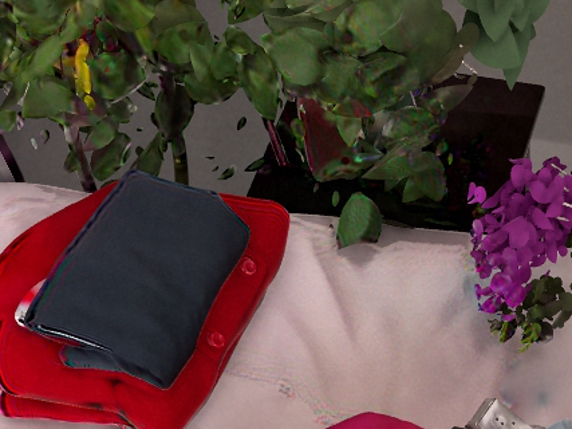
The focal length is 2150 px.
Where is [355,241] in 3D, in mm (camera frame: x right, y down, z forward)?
(96, 38, 2955)

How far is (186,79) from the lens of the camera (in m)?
2.993

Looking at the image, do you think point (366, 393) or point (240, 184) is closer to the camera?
point (366, 393)

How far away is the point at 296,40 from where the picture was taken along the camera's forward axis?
2797 millimetres

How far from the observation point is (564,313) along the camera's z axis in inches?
107.51

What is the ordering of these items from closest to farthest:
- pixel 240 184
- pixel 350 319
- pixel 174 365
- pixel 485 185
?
pixel 174 365 → pixel 350 319 → pixel 485 185 → pixel 240 184

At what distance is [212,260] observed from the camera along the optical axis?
277.7 cm

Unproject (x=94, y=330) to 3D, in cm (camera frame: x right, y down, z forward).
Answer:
(-23.9, 14.5, 268.1)

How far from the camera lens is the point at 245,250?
2856mm

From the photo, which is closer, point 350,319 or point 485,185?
point 350,319

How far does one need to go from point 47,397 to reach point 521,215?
0.642 meters

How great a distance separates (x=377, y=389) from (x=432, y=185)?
0.316m

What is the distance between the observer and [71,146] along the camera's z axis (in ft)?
9.775

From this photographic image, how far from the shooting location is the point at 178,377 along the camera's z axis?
2.716 m

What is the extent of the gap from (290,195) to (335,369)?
361mm

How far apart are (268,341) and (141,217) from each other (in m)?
0.236

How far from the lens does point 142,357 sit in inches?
104.93

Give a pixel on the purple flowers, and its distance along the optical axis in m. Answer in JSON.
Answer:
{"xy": [563, 196], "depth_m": 2.770}

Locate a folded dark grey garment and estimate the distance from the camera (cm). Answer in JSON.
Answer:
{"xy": [123, 271], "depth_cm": 274.0}

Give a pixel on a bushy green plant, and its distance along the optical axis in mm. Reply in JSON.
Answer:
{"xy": [351, 52], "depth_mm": 2783}
